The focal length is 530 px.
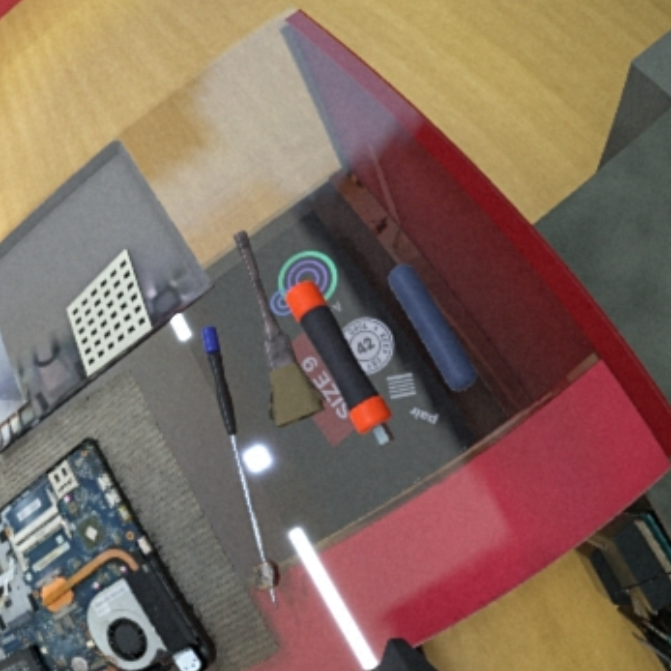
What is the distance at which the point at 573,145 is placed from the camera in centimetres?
134.0

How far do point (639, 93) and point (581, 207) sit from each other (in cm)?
29.0

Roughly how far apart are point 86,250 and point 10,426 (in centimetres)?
21.1

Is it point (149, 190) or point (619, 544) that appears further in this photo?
point (619, 544)

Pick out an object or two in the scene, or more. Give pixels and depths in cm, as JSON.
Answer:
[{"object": "flat brush", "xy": [291, 378], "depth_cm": 42.9}, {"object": "woven mat", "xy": [93, 414], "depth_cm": 47.1}, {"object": "long screwdriver", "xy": [271, 577], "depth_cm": 38.9}, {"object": "open laptop chassis", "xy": [66, 567], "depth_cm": 42.4}]

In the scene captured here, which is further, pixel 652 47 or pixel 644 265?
pixel 652 47

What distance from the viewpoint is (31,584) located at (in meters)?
0.426

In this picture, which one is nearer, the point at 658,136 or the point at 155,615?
the point at 155,615

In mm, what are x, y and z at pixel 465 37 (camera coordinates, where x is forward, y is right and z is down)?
(1502, 456, -928)

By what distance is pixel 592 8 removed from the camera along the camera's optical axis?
1.426 metres

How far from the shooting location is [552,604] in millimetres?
1084

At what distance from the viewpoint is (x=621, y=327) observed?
61.6 cm

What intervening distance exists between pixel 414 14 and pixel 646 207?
1297 millimetres

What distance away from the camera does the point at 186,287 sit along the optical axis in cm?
48.2

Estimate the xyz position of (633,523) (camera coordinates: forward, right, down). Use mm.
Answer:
(801, 529, 326)

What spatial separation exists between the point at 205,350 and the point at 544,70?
4.816ft

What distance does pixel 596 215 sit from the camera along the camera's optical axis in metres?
0.656

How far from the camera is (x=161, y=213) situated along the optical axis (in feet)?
1.651
